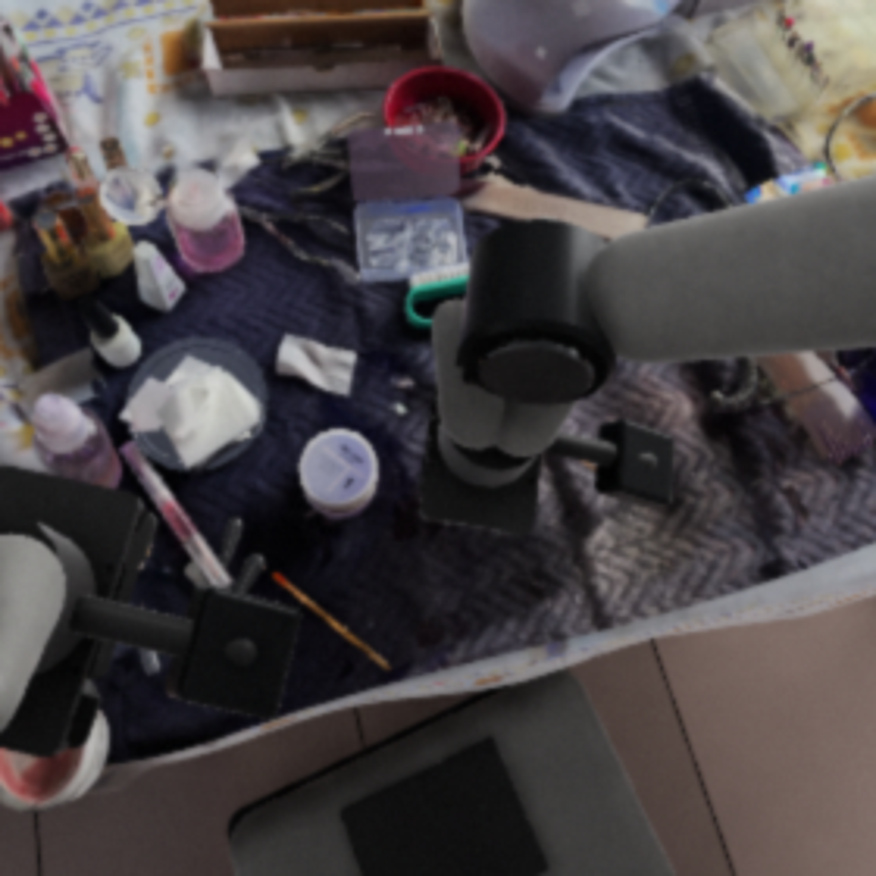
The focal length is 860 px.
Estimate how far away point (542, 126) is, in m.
0.743
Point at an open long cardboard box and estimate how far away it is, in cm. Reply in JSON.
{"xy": [236, 70], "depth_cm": 72.5}
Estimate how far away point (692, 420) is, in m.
0.636
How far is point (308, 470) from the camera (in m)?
0.565
